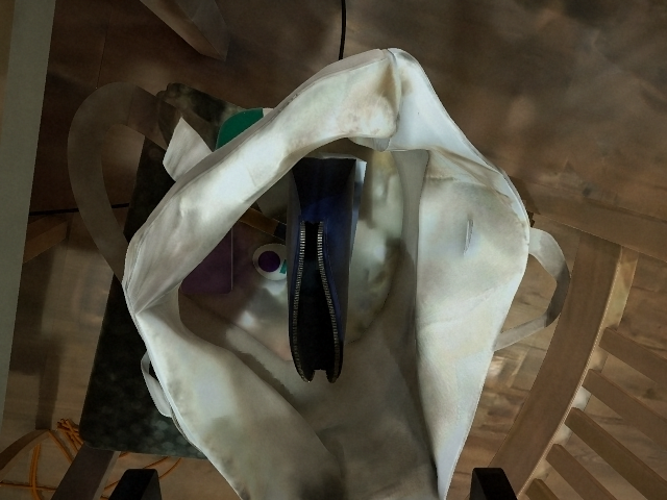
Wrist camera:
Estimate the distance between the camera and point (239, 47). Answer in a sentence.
The range from the camera to point (239, 47) is 32.4 inches.
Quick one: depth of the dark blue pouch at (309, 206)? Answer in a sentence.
The camera is separated from the dark blue pouch at (309, 206) by 12.3 inches.
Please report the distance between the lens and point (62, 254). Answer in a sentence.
The distance between the lens and point (62, 254) is 35.0 inches.
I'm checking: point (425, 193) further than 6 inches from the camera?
Yes
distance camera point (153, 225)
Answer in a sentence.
The depth at point (153, 225) is 9.6 inches.
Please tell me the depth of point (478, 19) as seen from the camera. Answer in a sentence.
From the lens, point (478, 19) is about 33.9 inches away.
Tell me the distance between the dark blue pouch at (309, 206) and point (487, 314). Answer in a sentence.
A string stretched from the dark blue pouch at (309, 206) to point (487, 314) would measure 5.6 inches.
